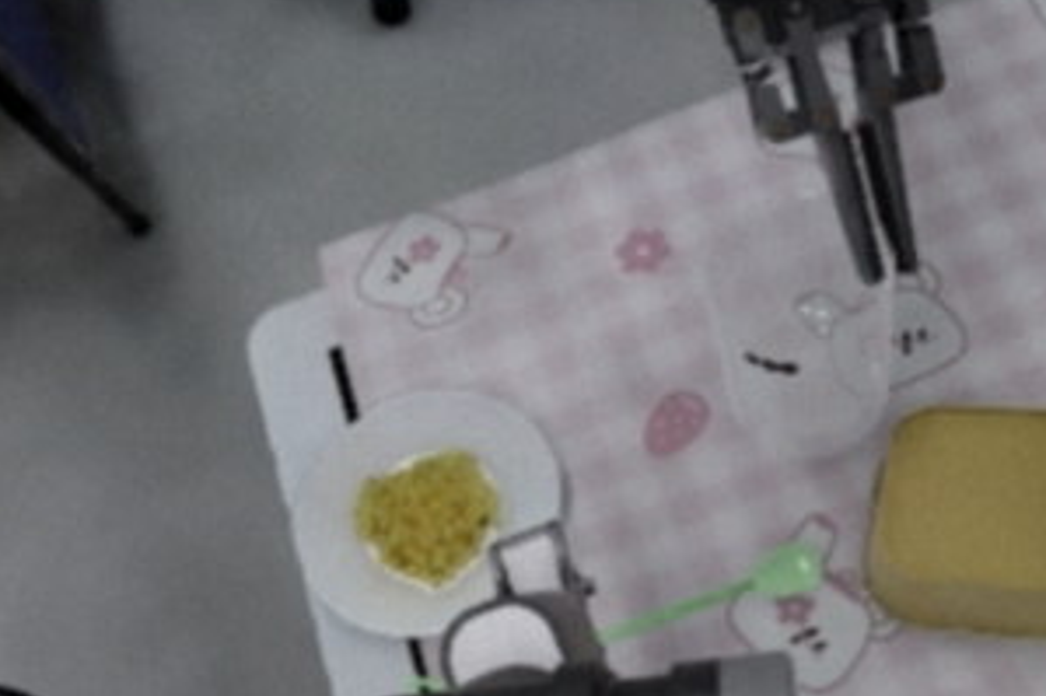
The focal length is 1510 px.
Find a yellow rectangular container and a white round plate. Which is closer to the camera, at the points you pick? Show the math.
Yellow rectangular container: pixel (1030, 519), depth ≈ 76.0 cm
White round plate: pixel (327, 536), depth ≈ 87.1 cm
Depths: 76.0 < 87.1
Closer to the camera: yellow rectangular container
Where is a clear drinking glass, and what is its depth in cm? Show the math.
Location: (774, 295)
Edge pixels: (799, 192), (799, 457)
Apparent size = 457 - 192 = 265 px
True size ≈ 12.0 cm
Distance = focal length · true size / apparent size = 1510 · 12.0 / 265 = 68.4 cm
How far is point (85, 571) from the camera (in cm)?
185.2
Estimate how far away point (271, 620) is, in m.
1.77
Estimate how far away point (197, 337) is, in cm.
196.6
